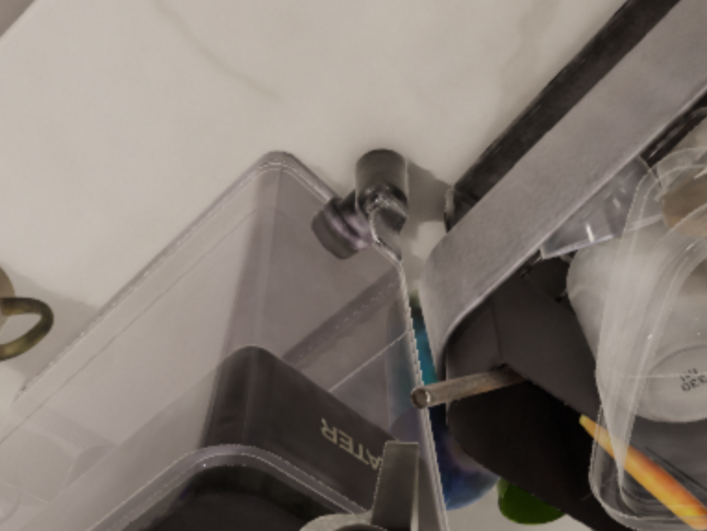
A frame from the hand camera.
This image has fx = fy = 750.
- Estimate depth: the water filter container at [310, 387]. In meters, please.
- 0.287 m
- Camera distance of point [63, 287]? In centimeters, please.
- 48.9 cm
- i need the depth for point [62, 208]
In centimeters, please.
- 45.8 cm
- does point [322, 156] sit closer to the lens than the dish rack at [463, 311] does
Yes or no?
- no
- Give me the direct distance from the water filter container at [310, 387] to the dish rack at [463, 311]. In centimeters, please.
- 9.1 cm
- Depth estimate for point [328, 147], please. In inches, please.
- 17.2 in
